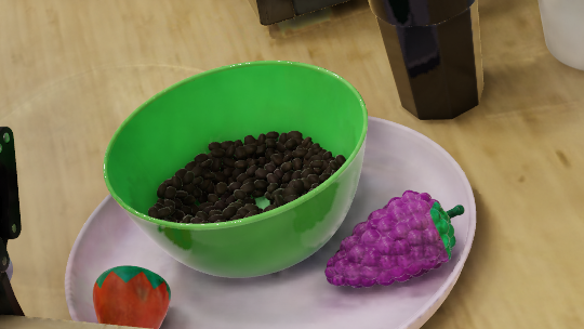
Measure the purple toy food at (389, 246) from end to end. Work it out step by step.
Actual span ≈ 8.8 cm
Edges: (327, 280), (463, 207)
Span in pixels = √((463 − 327)² + (280 − 207)²) = 154 px
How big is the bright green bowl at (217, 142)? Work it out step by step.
Actual span ≈ 15.6 cm
Edges: (103, 169), (360, 169)
Span in pixels = 360 − 103 = 257 px
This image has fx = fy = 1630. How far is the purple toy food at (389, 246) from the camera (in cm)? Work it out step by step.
Depth = focal length × actual span / span in pixels = 1630 × 8.8 / 154 = 93.1 cm
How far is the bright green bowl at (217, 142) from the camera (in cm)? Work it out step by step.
Depth = focal length × actual span / span in pixels = 1630 × 15.6 / 257 = 98.9 cm
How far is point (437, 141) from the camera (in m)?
1.031
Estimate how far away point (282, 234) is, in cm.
90.9
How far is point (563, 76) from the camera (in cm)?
105.9
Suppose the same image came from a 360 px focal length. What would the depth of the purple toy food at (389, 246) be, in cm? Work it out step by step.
Depth = focal length × actual span / span in pixels = 360 × 8.8 / 154 = 20.6 cm
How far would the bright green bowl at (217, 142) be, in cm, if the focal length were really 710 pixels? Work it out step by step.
Depth = focal length × actual span / span in pixels = 710 × 15.6 / 257 = 43.1 cm
